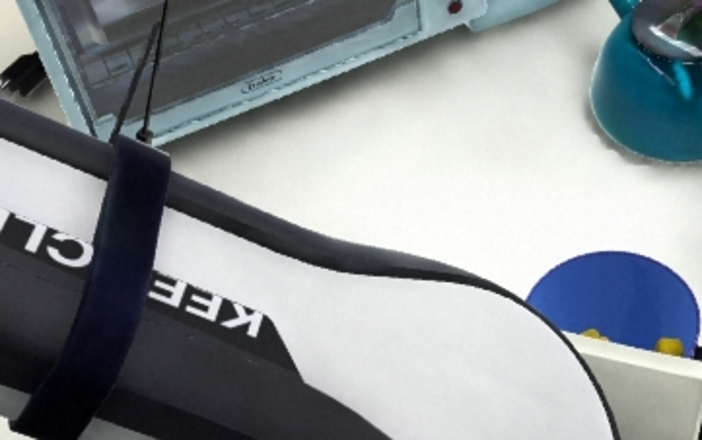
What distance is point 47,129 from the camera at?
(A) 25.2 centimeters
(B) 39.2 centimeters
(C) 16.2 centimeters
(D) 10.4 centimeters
A
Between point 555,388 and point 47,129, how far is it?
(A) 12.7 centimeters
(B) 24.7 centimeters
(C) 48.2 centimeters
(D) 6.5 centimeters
A
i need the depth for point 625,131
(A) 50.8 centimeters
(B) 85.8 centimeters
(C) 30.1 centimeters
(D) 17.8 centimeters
B
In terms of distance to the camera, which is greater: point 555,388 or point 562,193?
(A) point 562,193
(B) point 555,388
A
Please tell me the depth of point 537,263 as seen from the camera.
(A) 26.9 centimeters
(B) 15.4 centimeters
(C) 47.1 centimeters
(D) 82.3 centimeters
D
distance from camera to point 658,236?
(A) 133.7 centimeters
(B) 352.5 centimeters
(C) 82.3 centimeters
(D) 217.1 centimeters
C
